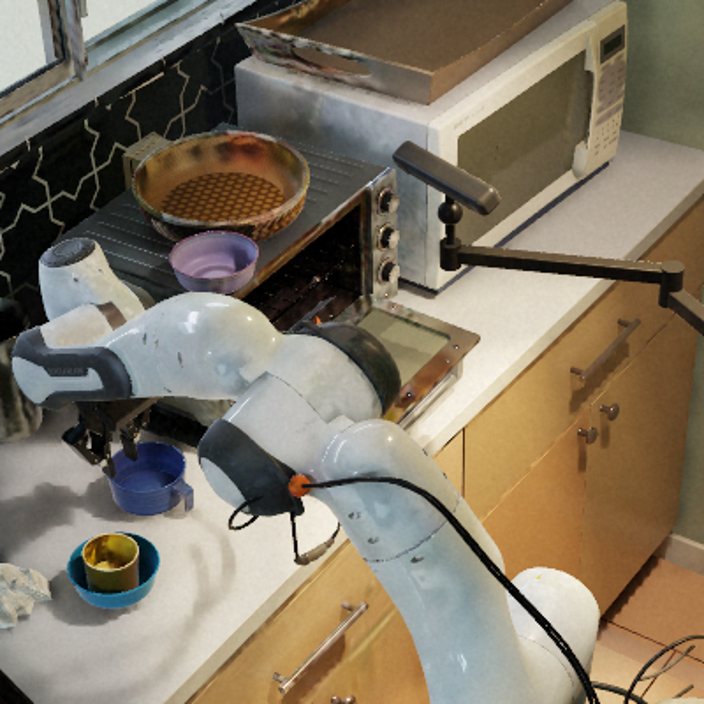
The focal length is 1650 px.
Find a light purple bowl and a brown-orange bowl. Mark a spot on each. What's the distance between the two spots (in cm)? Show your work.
Light purple bowl: pixel (196, 273), depth ≈ 220.5 cm
Brown-orange bowl: pixel (261, 196), depth ≈ 235.0 cm
Difference in the image plane ≈ 15.2 cm
Depth difference = 235.0 - 220.5 = 14.5 cm
Straight-line distance = sqrt(difference in the image plane^2 + depth difference^2) = sqrt(15.2^2 + 14.5^2) = 21.0 cm
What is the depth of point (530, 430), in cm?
256.4
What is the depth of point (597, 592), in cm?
306.0
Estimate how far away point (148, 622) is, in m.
2.047
